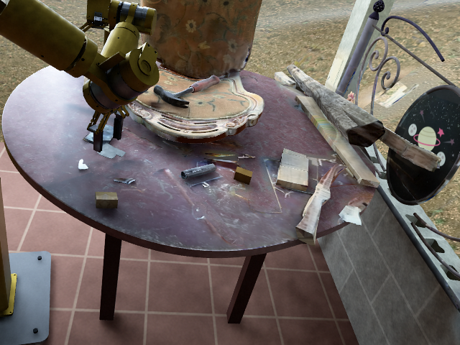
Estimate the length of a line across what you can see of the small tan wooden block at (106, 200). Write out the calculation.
True span: about 5.3 cm
Edge pixels: (94, 200), (117, 200)
Span in the image = 117 - 94 = 23 px
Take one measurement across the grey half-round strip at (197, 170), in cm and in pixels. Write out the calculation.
True span: about 11.0 cm
Edge pixels: (181, 175), (216, 166)
Span in the image = sqrt((216 - 181)^2 + (175 - 166)^2) = 36 px
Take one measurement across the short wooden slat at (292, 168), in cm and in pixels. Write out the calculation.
True span: about 9.8 cm
Edge pixels: (278, 166), (308, 172)
Span in the image = sqrt((308 - 278)^2 + (172 - 166)^2) = 31 px
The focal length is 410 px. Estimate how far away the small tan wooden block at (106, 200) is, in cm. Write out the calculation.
Distance from the camera = focal length * true span / span in the image = 410 * 5.3 / 23 = 94.5 cm
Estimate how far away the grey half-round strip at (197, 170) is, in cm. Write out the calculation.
Distance from the camera = focal length * true span / span in the image = 410 * 11.0 / 36 = 125.3 cm
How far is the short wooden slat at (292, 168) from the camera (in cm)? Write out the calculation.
Distance from the camera = focal length * true span / span in the image = 410 * 9.8 / 31 = 129.6 cm
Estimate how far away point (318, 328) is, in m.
1.839
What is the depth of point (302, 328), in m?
1.820
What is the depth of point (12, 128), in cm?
120.0
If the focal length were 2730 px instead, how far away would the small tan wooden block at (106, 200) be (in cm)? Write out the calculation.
Distance from the camera = focal length * true span / span in the image = 2730 * 5.3 / 23 = 629.1 cm
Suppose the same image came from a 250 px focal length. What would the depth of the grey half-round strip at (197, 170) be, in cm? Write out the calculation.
Distance from the camera = focal length * true span / span in the image = 250 * 11.0 / 36 = 76.4 cm
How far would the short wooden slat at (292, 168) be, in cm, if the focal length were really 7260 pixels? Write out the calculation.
Distance from the camera = focal length * true span / span in the image = 7260 * 9.8 / 31 = 2295.1 cm
